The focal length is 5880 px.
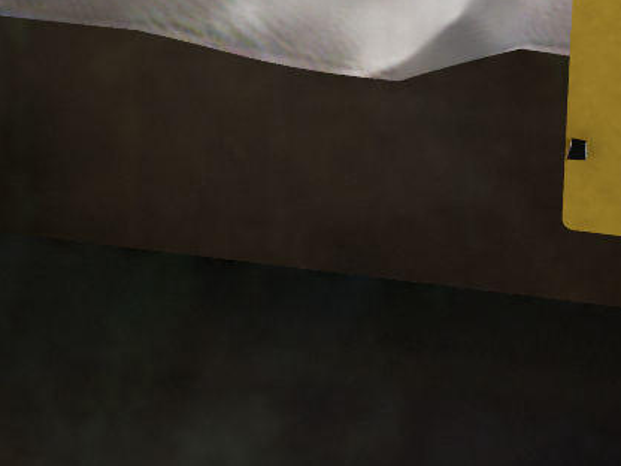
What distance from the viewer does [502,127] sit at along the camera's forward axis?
321.9 cm

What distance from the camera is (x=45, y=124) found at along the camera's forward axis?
327.5cm

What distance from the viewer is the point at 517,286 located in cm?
328.7

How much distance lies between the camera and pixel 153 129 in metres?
3.264

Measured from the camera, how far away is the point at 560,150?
3.221 meters

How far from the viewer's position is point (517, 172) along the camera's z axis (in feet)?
10.619

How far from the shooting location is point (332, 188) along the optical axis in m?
3.267

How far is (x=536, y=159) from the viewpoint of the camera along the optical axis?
322.8 cm
